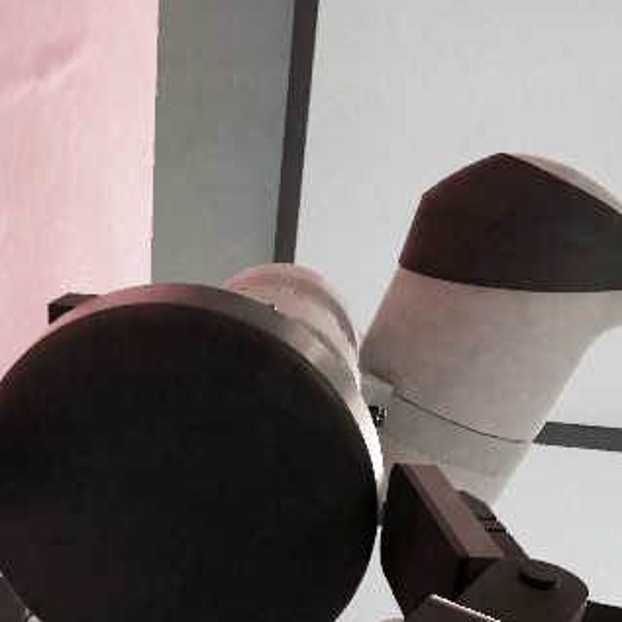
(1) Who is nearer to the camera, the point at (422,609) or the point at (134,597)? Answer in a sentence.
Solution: Measured from the camera, the closer of the point at (422,609) and the point at (134,597) is the point at (422,609).
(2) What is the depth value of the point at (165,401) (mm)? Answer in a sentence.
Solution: In camera coordinates, the point at (165,401) has a depth of 142 millimeters.
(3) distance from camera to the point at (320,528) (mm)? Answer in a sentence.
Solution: In this image, the depth of the point at (320,528) is roughly 146 millimeters.
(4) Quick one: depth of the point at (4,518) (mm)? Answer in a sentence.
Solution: Seen from the camera, the point at (4,518) lies at a depth of 148 millimeters.
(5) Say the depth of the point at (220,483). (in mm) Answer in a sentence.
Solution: From the viewpoint of this photo, the point at (220,483) is 145 millimeters away.
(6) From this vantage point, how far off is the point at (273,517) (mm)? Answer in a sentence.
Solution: The photo places the point at (273,517) at a depth of 146 millimeters.
